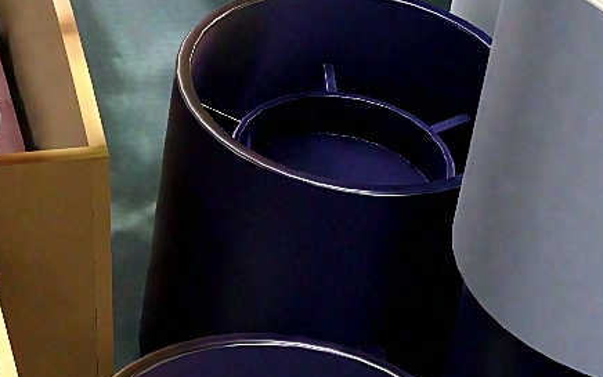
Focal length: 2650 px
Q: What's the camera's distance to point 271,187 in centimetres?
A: 38.8cm
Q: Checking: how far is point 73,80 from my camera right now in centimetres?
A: 39.2cm
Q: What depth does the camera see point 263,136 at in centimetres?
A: 42.7cm
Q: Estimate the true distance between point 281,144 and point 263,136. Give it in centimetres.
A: 0.4cm
